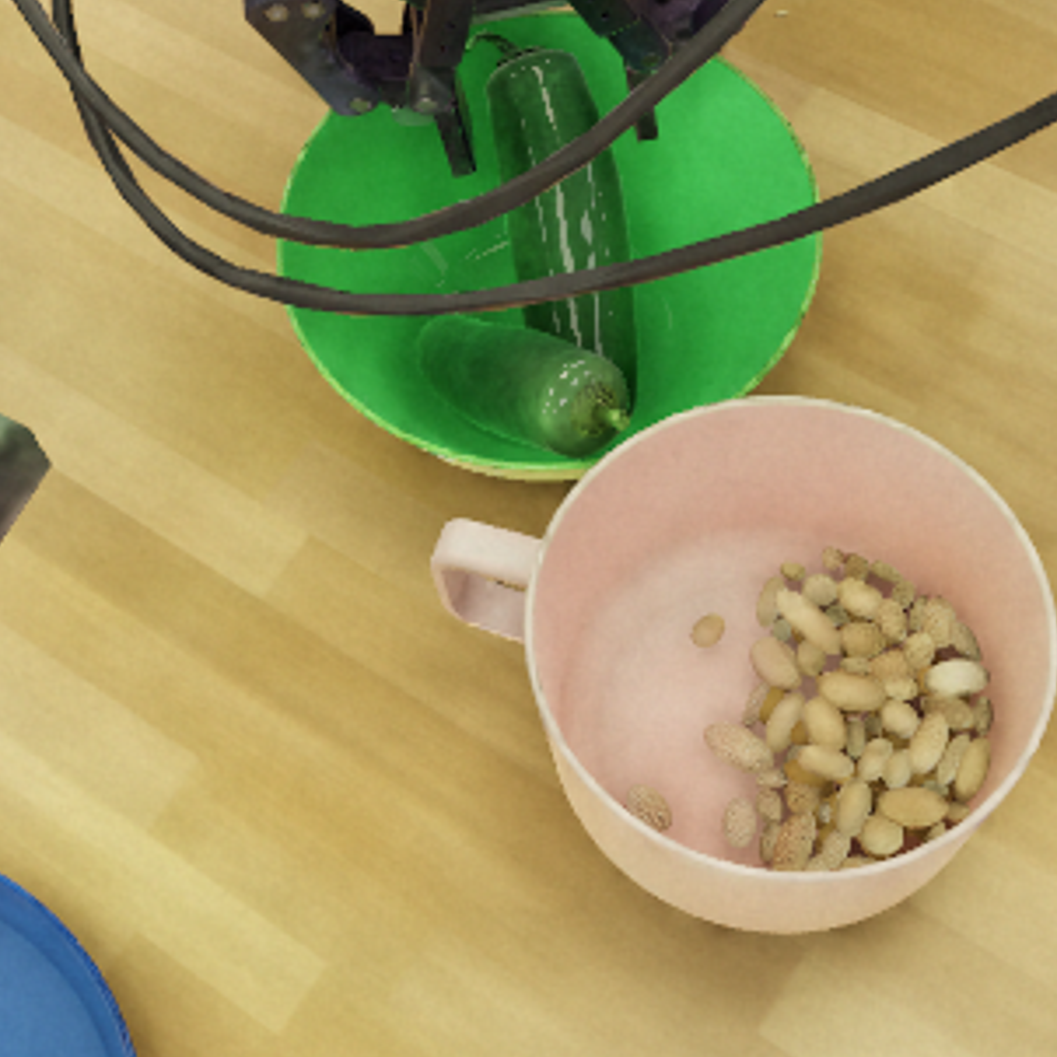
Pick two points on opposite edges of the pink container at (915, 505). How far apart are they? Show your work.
True size: about 13.1 cm
Opposite edges: (644, 427), (932, 878)
Apparent size = sqrt((932 - 644)^2 + (878 - 427)^2) = 535 px
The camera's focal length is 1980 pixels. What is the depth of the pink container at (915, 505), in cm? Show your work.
Distance from the camera = focal length * true size / apparent size = 1980 * 13.1 / 535 = 48.5 cm
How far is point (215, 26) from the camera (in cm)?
71.2
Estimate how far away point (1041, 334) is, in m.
0.606
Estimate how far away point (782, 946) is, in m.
0.536
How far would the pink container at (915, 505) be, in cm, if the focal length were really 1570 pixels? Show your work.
Distance from the camera = focal length * true size / apparent size = 1570 * 13.1 / 535 = 38.4 cm
